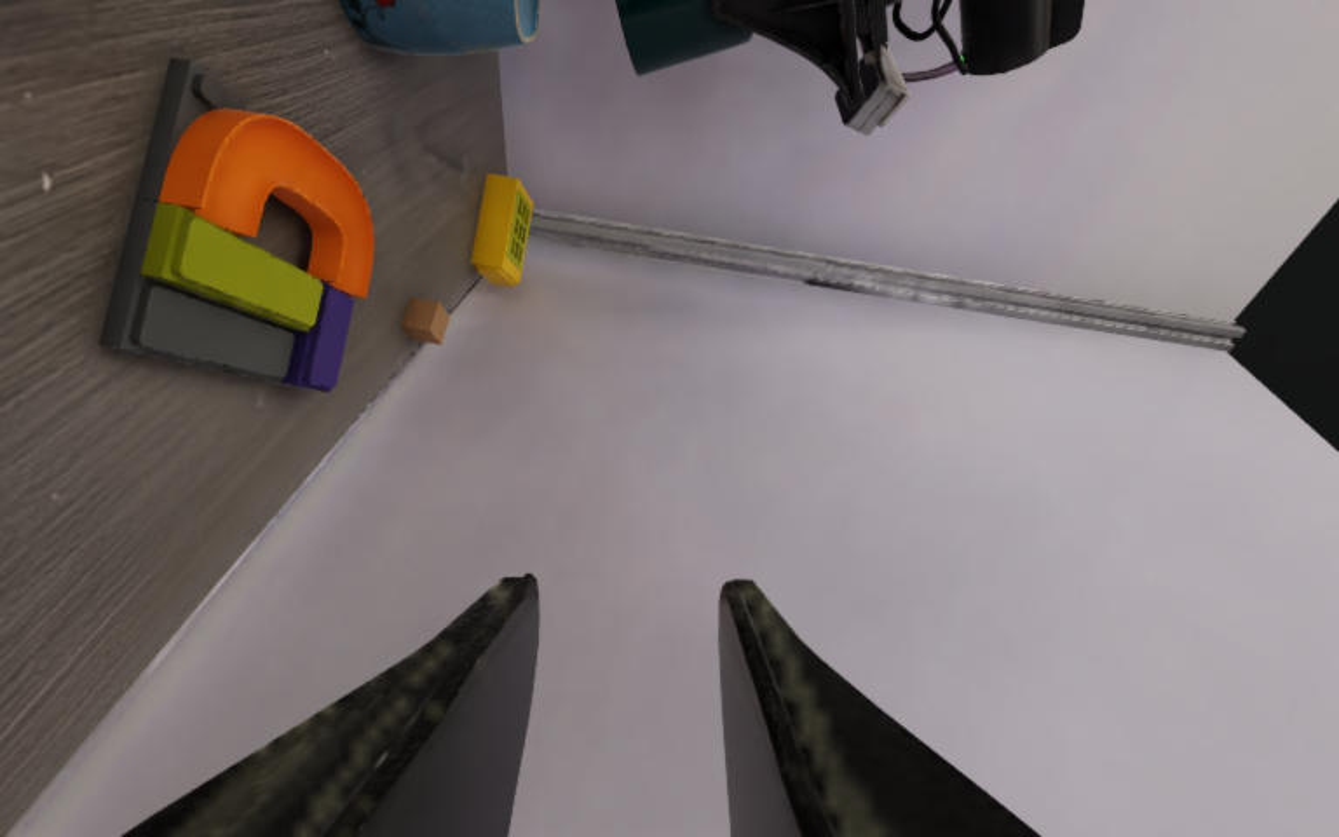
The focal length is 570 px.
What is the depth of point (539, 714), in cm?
32.1
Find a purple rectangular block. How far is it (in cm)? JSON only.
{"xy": [311, 353], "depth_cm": 33.6}
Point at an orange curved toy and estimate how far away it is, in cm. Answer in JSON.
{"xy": [204, 173], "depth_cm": 24.3}
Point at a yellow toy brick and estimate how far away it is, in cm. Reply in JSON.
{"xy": [490, 239], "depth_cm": 59.4}
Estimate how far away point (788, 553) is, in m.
0.424
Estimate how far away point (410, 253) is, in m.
0.472
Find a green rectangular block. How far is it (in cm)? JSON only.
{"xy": [232, 262], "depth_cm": 26.7}
